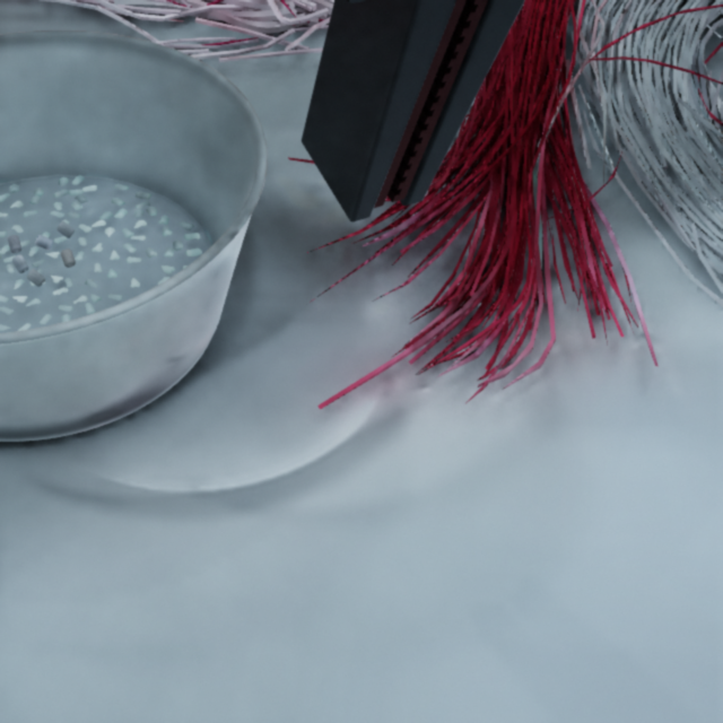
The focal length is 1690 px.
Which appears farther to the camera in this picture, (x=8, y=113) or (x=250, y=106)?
(x=8, y=113)

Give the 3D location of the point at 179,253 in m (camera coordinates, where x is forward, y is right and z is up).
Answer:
(0.441, -0.047, 0.028)

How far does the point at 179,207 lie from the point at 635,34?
15.5 centimetres

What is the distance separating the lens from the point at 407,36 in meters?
0.30

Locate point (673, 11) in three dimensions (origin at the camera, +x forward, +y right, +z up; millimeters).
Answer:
(519, 96, 107)

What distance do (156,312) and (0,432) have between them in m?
0.05

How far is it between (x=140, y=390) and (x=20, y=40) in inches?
4.38

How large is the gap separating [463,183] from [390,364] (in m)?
0.07

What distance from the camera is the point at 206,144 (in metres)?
0.44

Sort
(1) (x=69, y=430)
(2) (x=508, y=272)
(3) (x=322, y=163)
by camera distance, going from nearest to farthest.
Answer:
(3) (x=322, y=163)
(1) (x=69, y=430)
(2) (x=508, y=272)

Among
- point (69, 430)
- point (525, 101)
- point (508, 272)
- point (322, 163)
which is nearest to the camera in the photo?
point (322, 163)

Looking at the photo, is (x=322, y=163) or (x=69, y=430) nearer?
(x=322, y=163)

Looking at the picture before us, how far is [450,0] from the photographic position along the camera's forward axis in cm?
29.3

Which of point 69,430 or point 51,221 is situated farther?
point 51,221

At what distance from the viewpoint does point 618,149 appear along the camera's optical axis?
1.583 feet

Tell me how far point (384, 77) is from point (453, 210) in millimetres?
155

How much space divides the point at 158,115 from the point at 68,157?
0.03 meters

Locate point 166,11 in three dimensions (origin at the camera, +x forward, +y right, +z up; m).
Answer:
(0.543, -0.062, 0.112)

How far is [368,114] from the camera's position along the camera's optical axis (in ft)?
1.05

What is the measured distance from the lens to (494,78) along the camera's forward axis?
50.6cm

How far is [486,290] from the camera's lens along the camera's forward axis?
17.26 inches

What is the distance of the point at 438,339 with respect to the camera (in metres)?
0.43

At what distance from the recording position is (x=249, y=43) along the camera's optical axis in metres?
0.54
